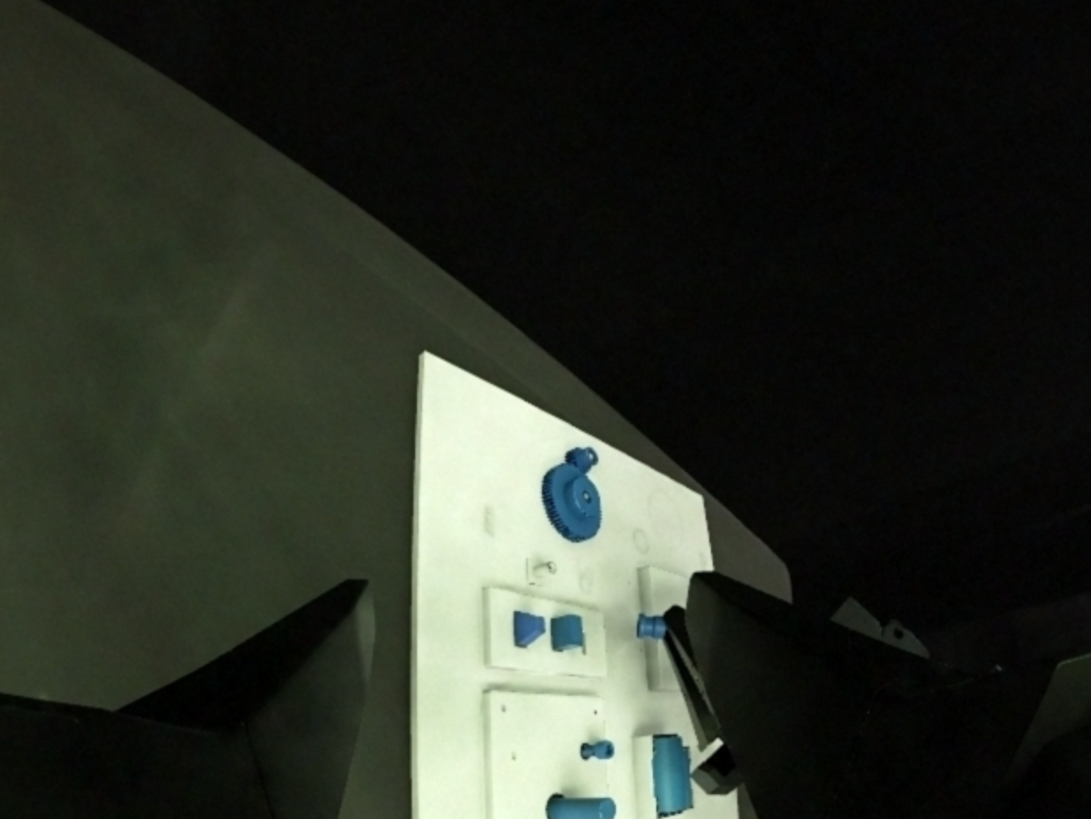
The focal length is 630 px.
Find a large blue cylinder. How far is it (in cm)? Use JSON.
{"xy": [674, 763], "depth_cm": 43.6}
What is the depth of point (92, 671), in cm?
22.5
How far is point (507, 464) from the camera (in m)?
0.456
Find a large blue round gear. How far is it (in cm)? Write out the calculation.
Position in the image: (560, 488)
Opposite edges: (554, 467), (590, 538)
Apparent span = √((590 - 554)² + (538 - 467)²) = 80 px
Physical span ≈ 6.2 cm
Distance = focal length · physical span / apparent span = 630 · 6.2 / 80 = 48.8 cm
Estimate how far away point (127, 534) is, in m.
0.256
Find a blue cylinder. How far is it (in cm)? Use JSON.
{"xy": [588, 811], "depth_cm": 34.4}
